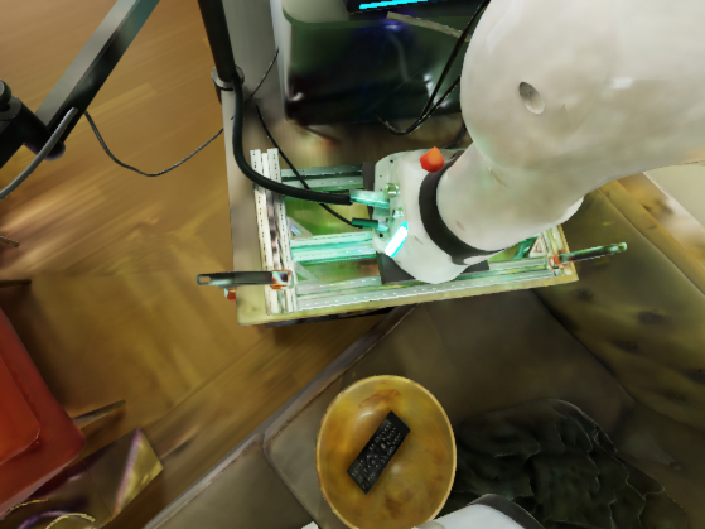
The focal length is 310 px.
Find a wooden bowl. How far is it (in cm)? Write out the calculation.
Pixel: (414, 470)
Edges: (315, 457), (456, 457)
Apparent size = 456 - 315 = 141 px
Actual size ~ 27.9 cm
Depth = focal length * actual size / apparent size = 310 * 27.9 / 141 = 61.3 cm
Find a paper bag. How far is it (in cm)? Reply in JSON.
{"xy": [120, 475], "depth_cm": 85.7}
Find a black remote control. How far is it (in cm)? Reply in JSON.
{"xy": [394, 436], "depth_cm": 68.8}
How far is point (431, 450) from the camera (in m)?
0.67
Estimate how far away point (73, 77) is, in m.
0.29
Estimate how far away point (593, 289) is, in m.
0.74
